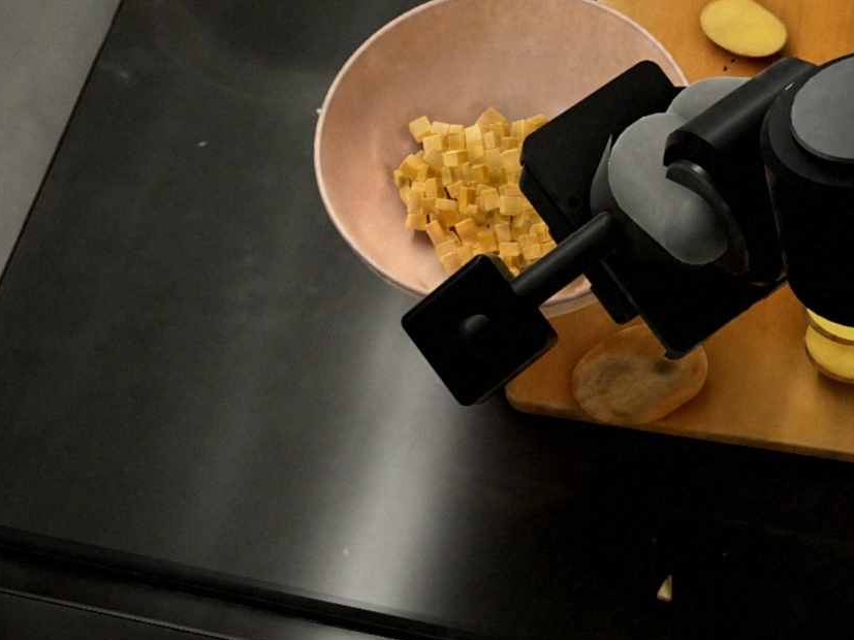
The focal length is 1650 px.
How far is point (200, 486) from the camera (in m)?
0.80
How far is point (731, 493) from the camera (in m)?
0.78
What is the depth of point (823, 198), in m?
0.45
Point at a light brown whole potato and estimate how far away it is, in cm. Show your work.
Position in the image: (618, 376)
Edge pixels: (613, 334), (665, 415)
Apparent size = √((665 − 613)² + (415 − 334)²) = 96 px
Physical size ≈ 4.7 cm
Distance = focal length × physical size / apparent size = 1650 × 4.7 / 96 = 80.8 cm
